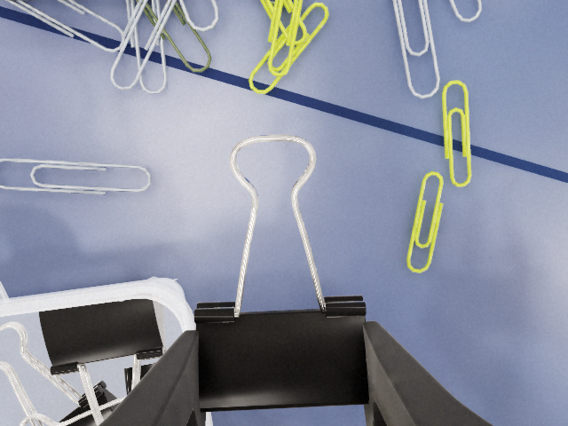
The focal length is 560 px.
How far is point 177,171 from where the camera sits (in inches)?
6.50

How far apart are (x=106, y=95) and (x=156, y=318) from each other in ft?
0.213

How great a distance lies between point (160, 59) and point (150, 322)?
0.244 feet

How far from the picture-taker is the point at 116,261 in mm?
169

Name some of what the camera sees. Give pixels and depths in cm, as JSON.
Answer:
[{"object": "black binder clip", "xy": [331, 375], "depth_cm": 10.3}]

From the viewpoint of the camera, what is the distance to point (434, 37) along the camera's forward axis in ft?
0.525

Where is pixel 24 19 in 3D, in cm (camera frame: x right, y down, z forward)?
(-7.2, -5.4, 15.7)

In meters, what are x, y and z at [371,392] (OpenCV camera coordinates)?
(0.015, 0.031, 0.098)

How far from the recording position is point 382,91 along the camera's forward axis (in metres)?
0.162

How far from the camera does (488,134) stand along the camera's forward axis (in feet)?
0.541

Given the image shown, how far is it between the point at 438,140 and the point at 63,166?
109mm

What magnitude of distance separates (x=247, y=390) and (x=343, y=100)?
0.300ft

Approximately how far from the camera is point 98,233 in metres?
0.168

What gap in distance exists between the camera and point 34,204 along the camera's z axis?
0.166m

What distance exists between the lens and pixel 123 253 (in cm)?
16.9
